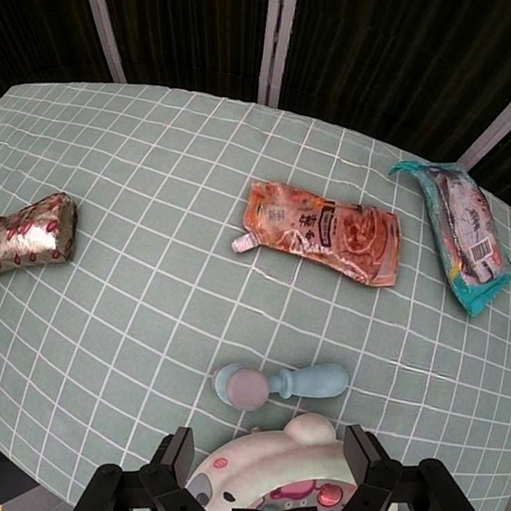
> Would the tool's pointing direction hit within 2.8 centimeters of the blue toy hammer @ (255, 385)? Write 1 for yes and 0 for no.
1
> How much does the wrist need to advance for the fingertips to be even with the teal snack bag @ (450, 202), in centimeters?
16.9 centimeters
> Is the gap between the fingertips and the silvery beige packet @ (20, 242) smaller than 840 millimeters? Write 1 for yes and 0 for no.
1
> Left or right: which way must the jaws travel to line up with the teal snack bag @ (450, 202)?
right
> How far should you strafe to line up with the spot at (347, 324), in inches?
right 3.4 inches
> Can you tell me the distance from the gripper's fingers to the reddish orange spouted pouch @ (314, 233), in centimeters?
21.0 centimeters
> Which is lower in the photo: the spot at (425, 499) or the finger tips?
the spot at (425, 499)
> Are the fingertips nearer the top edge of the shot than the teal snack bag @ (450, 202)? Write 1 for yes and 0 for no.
0
